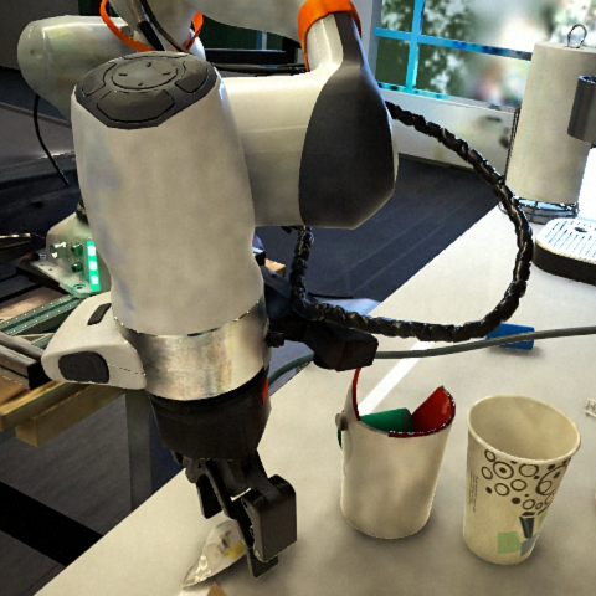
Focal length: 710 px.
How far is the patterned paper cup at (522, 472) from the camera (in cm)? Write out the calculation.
Actual size ≈ 13.2 cm
Edges: (520, 562), (524, 396)
Apparent size = √((524 − 520)² + (562 − 396)²) = 166 px
Depth = focal length × actual size / apparent size = 710 × 13.2 / 166 = 56.5 cm
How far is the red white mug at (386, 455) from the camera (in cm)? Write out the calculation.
Actual size ≈ 7.5 cm
Edges: (352, 446), (440, 469)
Apparent size = √((440 − 352)² + (469 − 446)²) = 91 px
Depth = focal length × actual size / apparent size = 710 × 7.5 / 91 = 58.5 cm
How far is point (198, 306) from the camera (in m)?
0.383
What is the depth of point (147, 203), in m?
0.344
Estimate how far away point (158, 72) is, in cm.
35.4
